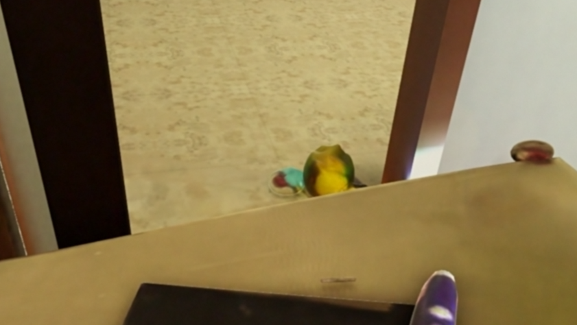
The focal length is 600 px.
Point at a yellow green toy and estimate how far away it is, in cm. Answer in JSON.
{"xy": [319, 178], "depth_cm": 149.7}
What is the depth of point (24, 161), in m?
0.40
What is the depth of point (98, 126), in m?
0.30
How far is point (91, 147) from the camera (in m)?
0.31
